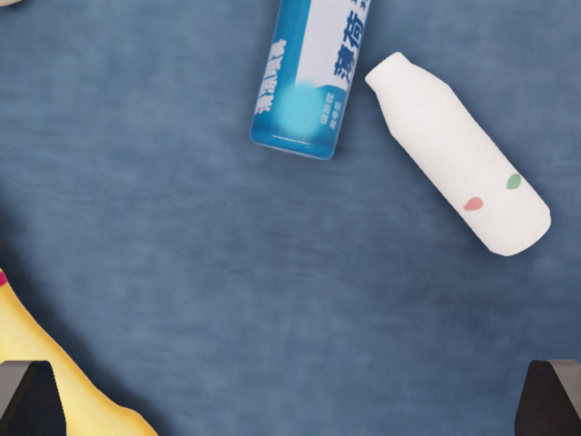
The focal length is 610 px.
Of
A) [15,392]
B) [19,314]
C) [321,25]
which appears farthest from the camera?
[19,314]

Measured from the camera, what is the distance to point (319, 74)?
11.30 inches

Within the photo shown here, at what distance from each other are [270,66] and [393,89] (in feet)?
0.204

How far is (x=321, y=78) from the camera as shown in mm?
288

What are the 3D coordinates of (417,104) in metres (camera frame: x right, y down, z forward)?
(0.062, -0.055, 0.297)

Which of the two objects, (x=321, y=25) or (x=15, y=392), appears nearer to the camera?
(x=15, y=392)

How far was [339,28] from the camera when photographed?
28.7 centimetres

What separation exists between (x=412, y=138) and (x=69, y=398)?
0.218 m

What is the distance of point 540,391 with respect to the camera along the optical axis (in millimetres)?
103

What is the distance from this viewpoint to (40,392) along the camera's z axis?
0.103 meters

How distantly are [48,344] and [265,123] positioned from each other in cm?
16.0

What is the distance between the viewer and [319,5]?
0.284m

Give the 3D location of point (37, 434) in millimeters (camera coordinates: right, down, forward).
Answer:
(-43, 37, 102)

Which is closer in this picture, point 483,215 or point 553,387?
point 553,387

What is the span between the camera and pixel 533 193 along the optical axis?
306mm

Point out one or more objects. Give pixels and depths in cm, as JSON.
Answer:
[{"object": "white bottle", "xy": [487, 204], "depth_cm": 30.0}, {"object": "blue spray bottle", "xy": [316, 95], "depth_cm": 28.8}]

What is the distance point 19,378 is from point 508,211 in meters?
0.252

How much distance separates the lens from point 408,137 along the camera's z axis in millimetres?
303
